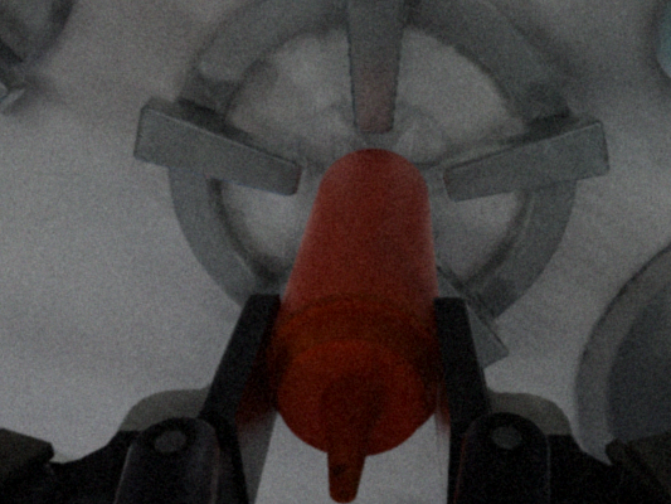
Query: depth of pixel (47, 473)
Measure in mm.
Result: 90 millimetres
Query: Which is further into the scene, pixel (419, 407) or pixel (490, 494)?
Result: Pixel (419, 407)
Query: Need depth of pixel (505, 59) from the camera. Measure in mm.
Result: 182 millimetres
